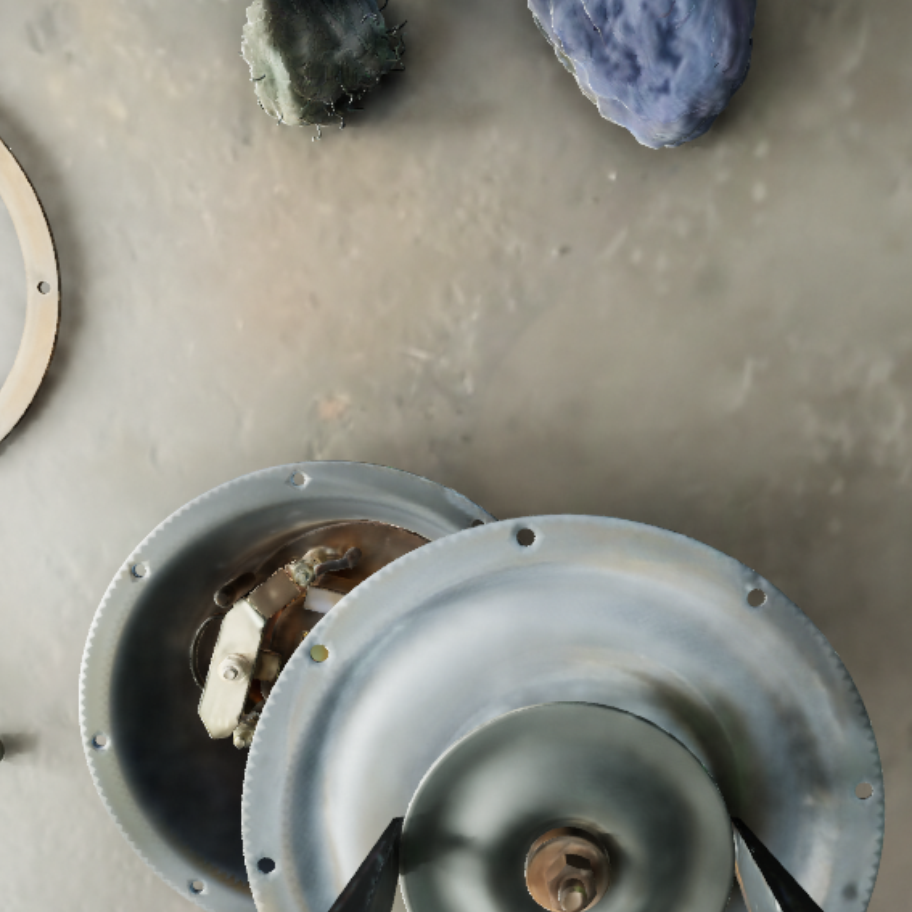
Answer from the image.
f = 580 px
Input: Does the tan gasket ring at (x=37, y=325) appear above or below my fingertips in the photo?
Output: above
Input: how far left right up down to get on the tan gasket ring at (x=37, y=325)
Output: 162 mm left; 108 mm up
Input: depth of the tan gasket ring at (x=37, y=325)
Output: 181 mm
